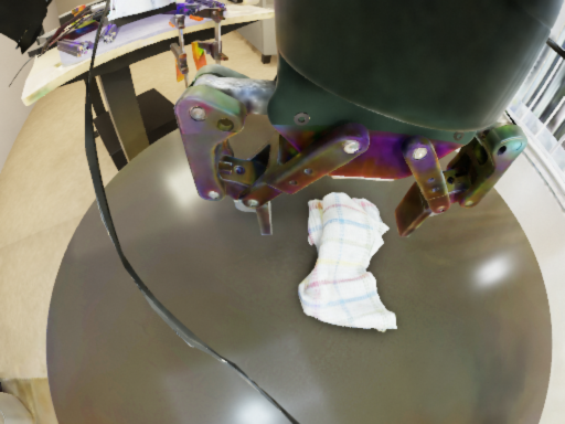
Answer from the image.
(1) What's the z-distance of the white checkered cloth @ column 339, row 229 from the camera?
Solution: It's roughly 32.4 centimeters from the lens.
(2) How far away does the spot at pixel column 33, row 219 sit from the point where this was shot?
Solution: Around 100.3 centimeters.
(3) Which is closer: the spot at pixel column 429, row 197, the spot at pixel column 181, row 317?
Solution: It looks like the spot at pixel column 429, row 197 is nearer.
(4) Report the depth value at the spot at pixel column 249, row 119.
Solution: Close to 49.0 centimeters.
